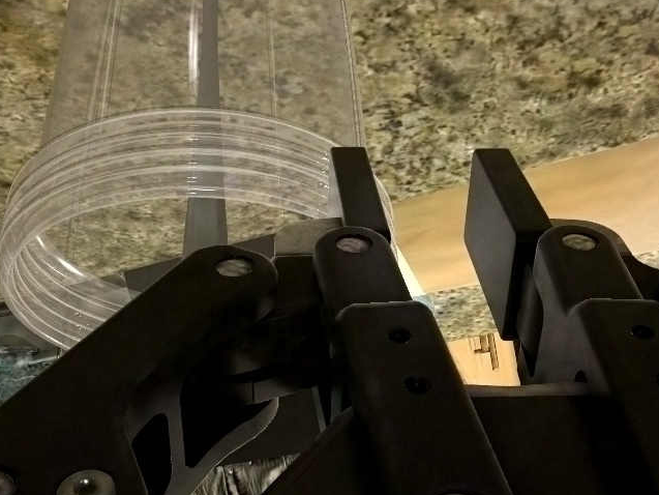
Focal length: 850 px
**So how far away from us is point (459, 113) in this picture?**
About 45.1 centimeters.

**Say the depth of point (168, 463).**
About 11.1 centimeters.

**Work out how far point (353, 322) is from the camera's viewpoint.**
About 10.3 centimeters.

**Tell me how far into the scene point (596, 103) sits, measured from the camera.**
About 45.0 centimeters.

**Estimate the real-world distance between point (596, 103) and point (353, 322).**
About 38.3 centimeters.

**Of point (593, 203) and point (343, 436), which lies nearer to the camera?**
Point (343, 436).

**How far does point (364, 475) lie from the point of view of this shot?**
About 9.1 centimeters.

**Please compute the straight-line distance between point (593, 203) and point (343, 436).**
About 63.9 centimeters.

